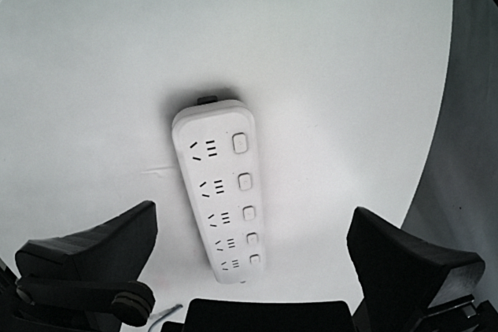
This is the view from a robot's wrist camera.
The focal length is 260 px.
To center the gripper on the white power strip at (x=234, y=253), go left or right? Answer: Left.
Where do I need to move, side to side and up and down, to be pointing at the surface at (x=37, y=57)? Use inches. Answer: 7.4 in left / 4.0 in up.
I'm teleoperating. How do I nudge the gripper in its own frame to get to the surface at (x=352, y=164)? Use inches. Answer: 5.0 in right / 1.4 in down / 7.3 in forward.
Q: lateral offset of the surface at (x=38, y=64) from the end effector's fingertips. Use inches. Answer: 7.4 in left.
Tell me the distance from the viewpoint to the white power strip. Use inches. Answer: 11.7 in.
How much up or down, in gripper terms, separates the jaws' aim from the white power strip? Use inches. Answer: 5.3 in down.
